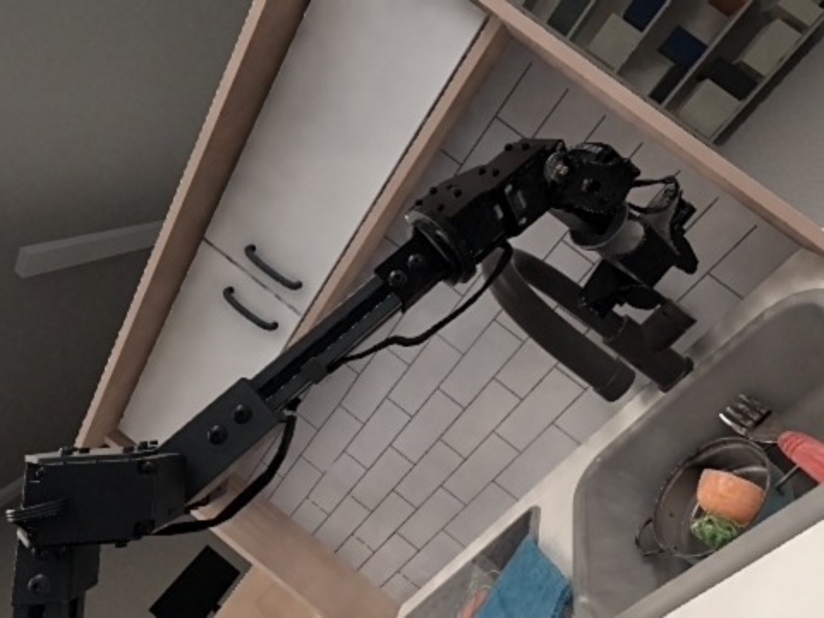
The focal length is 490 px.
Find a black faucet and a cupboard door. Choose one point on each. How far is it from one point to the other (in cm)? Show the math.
Black faucet: pixel (687, 320), depth ≈ 39.1 cm
Cupboard door: pixel (356, 50), depth ≈ 38.3 cm
Gap across the image ≈ 33.5 cm
Depth gap = 39.1 − 38.3 = 0.8 cm
Total distance = √(gap across the image² + depth gap²) = √(33.5² + 0.8²) = 33.5 cm
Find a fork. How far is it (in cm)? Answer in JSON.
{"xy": [816, 457], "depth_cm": 28.4}
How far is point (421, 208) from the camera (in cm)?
25.7
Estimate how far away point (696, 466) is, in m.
0.392
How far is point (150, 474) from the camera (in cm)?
19.3
